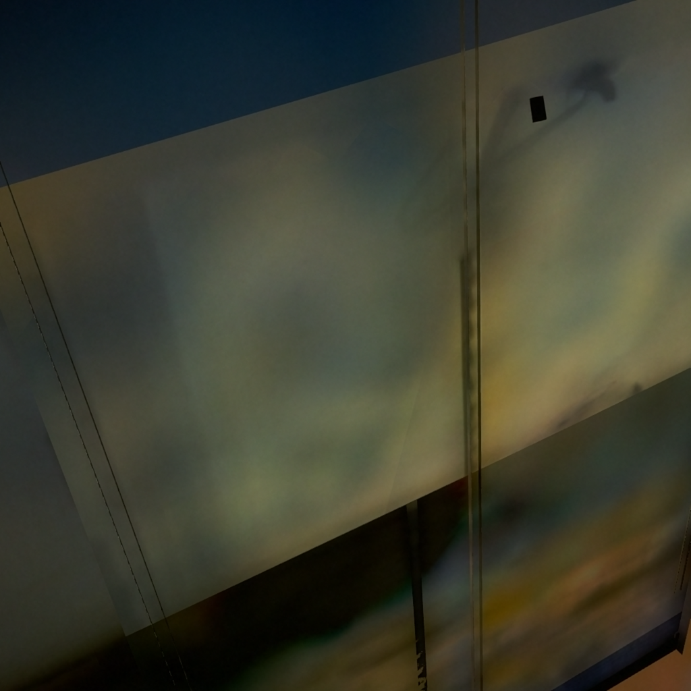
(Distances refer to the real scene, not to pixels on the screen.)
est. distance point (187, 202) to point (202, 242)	6.0 cm
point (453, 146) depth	126.6 cm
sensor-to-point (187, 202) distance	111.8 cm
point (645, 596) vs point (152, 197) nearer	point (152, 197)
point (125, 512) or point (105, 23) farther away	point (125, 512)
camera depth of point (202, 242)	115.6 cm
